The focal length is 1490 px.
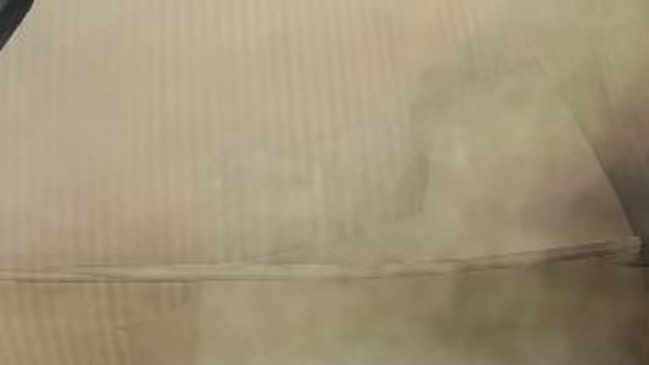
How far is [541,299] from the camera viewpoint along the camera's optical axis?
584 millimetres

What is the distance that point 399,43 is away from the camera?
0.646 meters

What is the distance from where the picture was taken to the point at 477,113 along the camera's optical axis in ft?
2.039

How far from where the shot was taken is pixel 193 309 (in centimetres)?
58.5

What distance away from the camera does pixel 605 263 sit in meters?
0.582

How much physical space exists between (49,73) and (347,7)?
131 mm

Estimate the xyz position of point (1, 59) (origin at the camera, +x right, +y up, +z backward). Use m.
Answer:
(-0.130, 0.050, -0.619)

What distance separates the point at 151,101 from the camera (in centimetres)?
61.5

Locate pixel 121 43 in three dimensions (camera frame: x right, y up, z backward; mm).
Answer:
(-84, 58, -629)

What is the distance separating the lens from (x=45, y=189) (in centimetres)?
59.0

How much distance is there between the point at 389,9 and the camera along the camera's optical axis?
658 mm

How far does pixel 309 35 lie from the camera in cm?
64.4

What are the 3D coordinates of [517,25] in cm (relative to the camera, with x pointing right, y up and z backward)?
(8.6, 7.0, -65.7)
